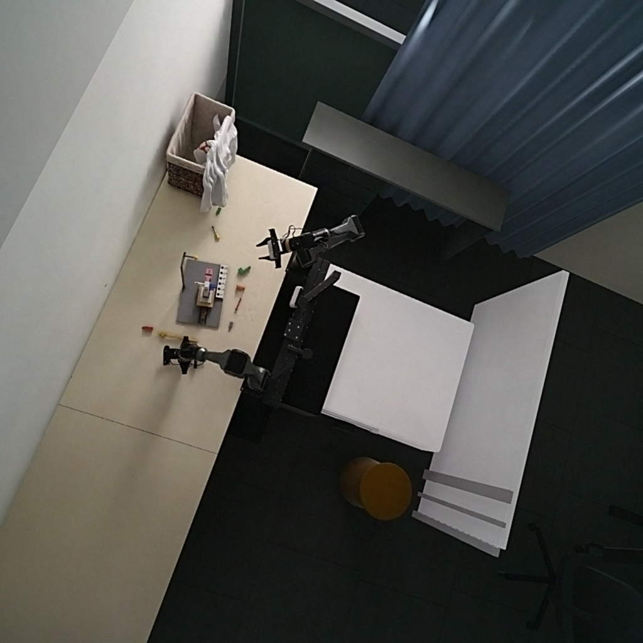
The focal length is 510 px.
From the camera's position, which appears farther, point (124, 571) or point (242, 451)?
point (242, 451)

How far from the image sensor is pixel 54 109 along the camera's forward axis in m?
1.175

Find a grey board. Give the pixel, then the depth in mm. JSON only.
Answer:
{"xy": [191, 308], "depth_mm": 2330}

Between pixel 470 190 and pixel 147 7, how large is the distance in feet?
6.232

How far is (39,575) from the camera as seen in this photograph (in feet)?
6.622

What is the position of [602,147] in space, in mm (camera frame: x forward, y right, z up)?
(2410, 1333, 824)

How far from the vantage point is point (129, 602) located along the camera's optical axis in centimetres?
207.5

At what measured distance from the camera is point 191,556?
284.3cm

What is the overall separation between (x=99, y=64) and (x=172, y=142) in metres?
0.778

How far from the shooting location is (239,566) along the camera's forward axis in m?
2.892

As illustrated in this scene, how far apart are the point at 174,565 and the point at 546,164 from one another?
2626mm

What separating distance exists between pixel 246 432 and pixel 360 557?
1253 millimetres

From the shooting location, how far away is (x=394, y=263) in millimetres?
3448

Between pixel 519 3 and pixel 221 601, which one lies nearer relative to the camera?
pixel 519 3

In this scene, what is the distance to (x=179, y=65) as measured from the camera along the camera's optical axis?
6.508 feet

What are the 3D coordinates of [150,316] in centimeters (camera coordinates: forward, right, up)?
(229.2, -77.2, 2.1)

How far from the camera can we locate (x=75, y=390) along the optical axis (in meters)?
2.168
